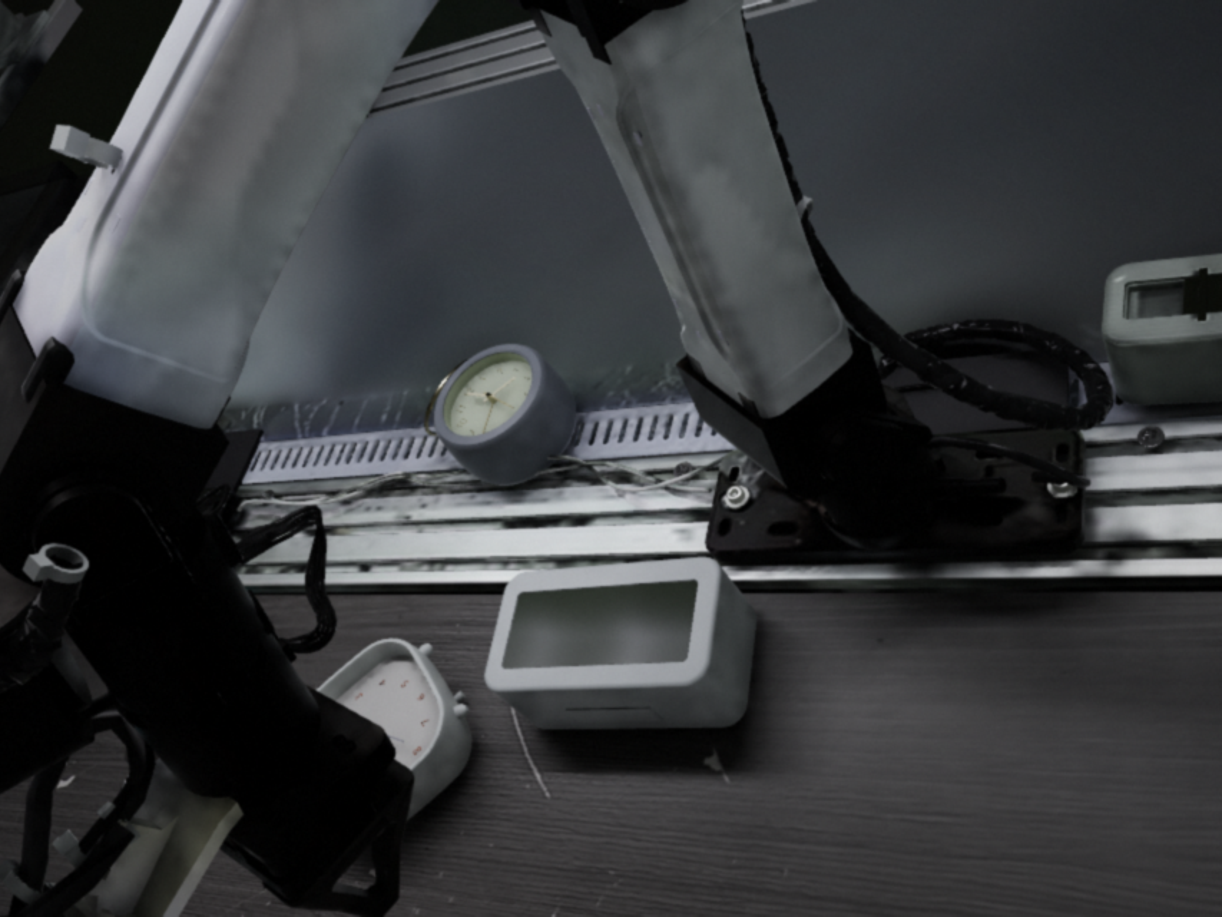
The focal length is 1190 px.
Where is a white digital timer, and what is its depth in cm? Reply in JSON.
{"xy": [616, 623], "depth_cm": 62.0}
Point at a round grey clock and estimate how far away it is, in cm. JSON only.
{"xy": [492, 400], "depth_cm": 77.7}
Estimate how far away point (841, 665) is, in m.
0.610
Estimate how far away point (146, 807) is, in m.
0.464
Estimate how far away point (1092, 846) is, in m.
0.510
